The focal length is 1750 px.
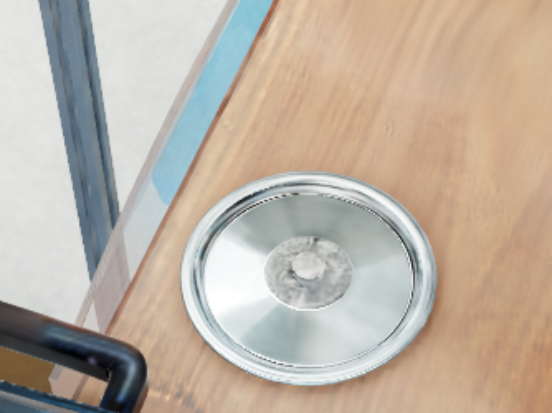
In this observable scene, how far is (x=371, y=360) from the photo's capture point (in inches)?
25.58

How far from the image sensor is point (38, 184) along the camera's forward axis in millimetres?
1565

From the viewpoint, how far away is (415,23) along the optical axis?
75.3 centimetres

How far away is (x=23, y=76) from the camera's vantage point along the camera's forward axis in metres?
1.64

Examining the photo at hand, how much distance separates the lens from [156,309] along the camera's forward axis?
669 mm

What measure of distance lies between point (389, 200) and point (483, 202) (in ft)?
0.13

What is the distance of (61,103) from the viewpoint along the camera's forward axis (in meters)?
1.02

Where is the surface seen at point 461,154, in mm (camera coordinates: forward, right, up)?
(711, 76, 21)

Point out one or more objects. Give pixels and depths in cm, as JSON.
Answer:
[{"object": "silver lid", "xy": [290, 314], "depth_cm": 66.3}]

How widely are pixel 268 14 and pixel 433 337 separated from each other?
0.579 ft

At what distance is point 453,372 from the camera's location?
651mm

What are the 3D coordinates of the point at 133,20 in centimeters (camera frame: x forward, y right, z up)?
(167.7, -13.5, 17.6)

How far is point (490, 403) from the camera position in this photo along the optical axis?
64.3cm
